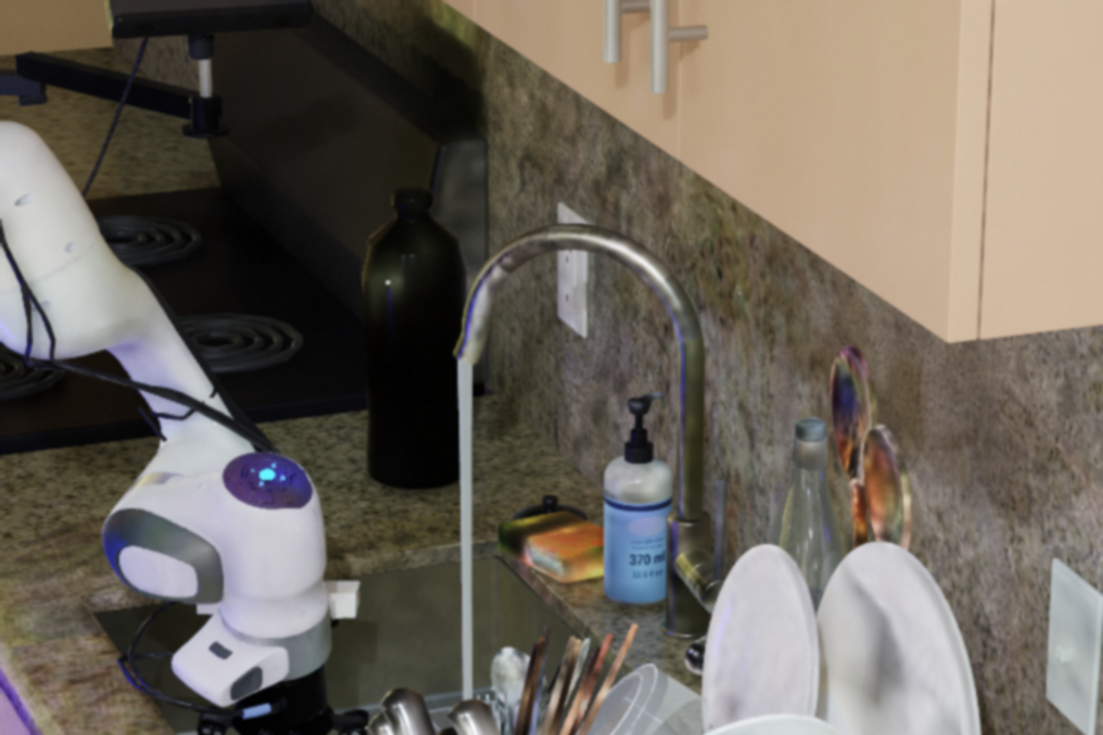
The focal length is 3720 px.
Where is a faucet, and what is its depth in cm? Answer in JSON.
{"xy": [653, 272], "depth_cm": 309.4}
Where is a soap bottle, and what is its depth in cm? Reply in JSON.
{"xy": [632, 506], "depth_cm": 321.9}
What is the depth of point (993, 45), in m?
2.03
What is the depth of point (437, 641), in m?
3.42
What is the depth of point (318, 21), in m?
4.09
